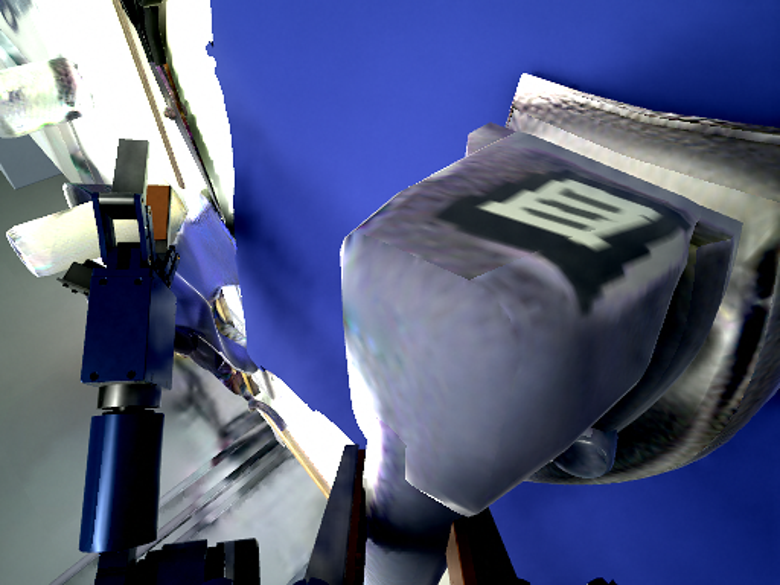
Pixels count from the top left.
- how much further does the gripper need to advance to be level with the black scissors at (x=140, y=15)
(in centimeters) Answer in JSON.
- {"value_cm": 33.0}
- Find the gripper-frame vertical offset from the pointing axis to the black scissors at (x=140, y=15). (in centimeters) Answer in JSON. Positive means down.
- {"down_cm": -21.6}
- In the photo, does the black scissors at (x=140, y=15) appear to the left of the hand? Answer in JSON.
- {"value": true}
